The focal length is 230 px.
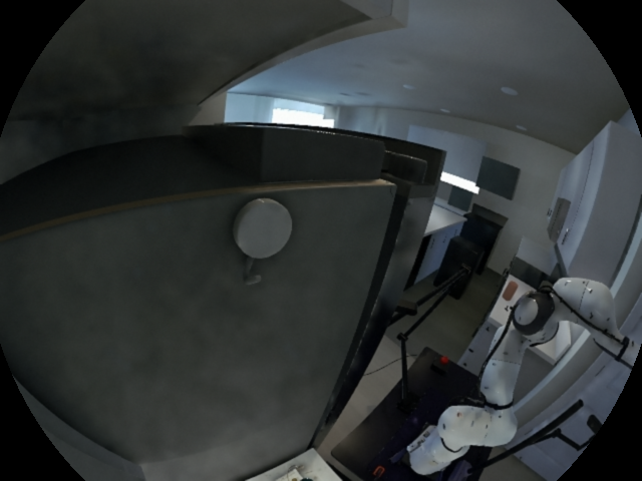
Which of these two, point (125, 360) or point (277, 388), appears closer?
point (125, 360)

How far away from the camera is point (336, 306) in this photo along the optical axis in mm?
212

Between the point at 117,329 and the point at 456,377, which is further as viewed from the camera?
the point at 456,377

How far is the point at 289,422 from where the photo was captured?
0.309 metres

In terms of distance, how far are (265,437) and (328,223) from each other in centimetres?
38.3

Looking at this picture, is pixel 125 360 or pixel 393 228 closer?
pixel 125 360

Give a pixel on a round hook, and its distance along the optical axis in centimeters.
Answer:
[266, 232], 12.2 centimeters

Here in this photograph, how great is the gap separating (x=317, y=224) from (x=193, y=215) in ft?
0.262

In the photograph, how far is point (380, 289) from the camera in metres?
0.256

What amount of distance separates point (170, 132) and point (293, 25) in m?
0.844

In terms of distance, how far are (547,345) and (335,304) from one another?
1805 millimetres

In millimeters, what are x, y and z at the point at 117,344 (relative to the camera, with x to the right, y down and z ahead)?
(-123, 63, 92)

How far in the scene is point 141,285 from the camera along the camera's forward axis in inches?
3.74

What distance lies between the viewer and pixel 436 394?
819 mm

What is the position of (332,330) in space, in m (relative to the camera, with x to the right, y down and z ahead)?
(0.012, 0.093, 0.229)

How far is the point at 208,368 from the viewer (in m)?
0.145

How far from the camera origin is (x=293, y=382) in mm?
237

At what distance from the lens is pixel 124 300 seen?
3.56 inches
